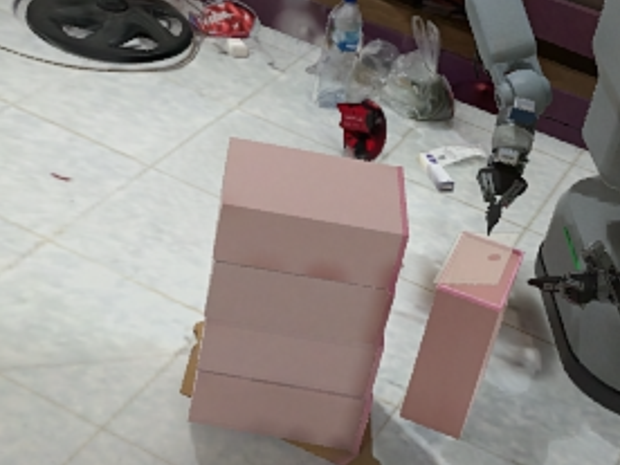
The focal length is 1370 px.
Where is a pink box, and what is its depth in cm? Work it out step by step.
Location: (349, 315)
Edges: (207, 287), (388, 319)
Span in the image = sqrt((388 - 207)**2 + (319 - 287)**2) = 184 px
Real span ~ 30.0 cm
Depth = focal length * real span / span in the image = 1370 * 30.0 / 184 = 223.4 cm
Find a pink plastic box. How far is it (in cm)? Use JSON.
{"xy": [445, 356], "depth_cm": 240.7}
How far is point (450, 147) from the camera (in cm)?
339.7
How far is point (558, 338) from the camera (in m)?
2.660
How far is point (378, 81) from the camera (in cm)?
359.1
